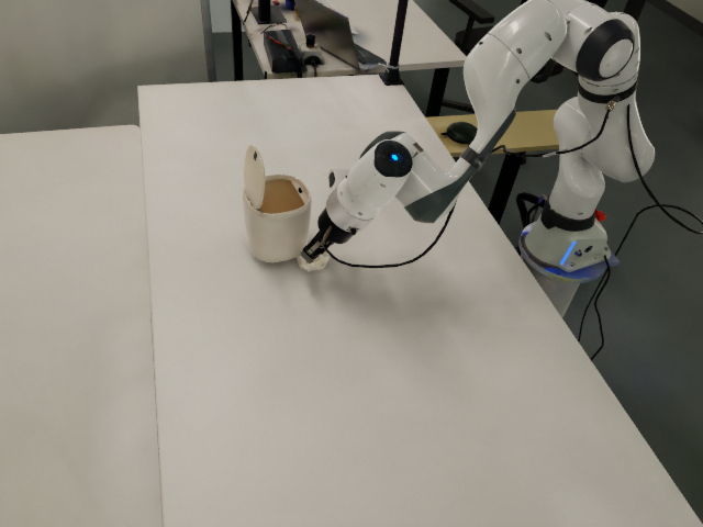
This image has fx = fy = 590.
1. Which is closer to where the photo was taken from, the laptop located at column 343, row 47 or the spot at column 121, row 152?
The spot at column 121, row 152.
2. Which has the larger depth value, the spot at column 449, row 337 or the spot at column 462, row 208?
The spot at column 462, row 208.
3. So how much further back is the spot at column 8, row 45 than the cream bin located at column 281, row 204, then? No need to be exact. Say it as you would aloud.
Thirty-four centimetres.
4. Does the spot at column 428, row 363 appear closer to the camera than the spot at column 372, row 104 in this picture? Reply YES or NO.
YES.
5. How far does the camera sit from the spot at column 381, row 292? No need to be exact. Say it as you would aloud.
One hundred twenty-one centimetres.
